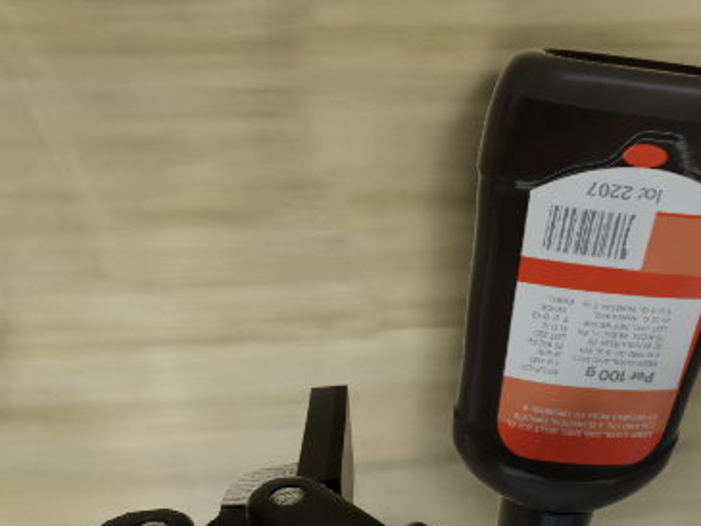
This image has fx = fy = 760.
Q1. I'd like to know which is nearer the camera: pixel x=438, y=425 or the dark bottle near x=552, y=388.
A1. The dark bottle near x=552, y=388 sits closer.

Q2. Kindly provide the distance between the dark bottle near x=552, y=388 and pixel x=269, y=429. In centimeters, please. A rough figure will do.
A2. Roughly 10 centimeters.

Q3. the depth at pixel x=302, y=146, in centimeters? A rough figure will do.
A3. Looks like 22 centimeters.

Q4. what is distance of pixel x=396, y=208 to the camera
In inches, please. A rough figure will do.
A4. I'd estimate 9 inches.

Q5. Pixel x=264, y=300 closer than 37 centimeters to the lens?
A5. yes

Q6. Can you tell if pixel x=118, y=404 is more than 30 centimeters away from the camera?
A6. no

